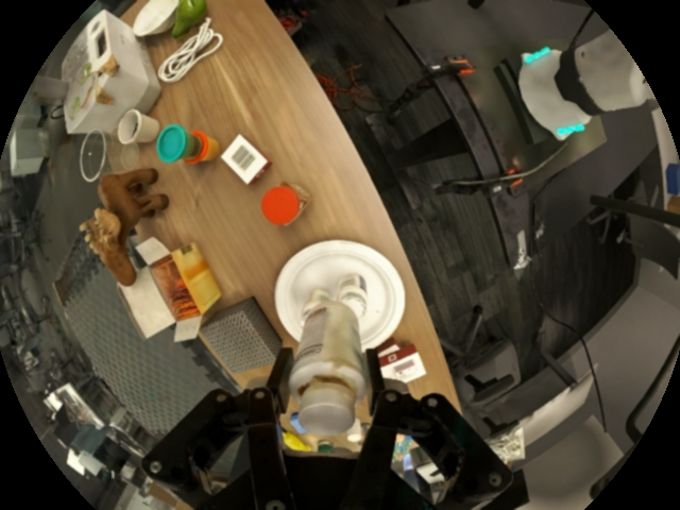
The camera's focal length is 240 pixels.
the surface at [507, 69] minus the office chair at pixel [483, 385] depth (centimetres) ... -68
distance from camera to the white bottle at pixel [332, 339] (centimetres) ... 13
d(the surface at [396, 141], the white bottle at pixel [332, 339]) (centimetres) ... 141
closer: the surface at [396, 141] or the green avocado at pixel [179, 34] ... green avocado at pixel [179, 34]
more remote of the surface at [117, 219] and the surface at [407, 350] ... surface at [407, 350]
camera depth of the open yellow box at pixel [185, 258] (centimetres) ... 34
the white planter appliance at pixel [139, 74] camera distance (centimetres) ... 23
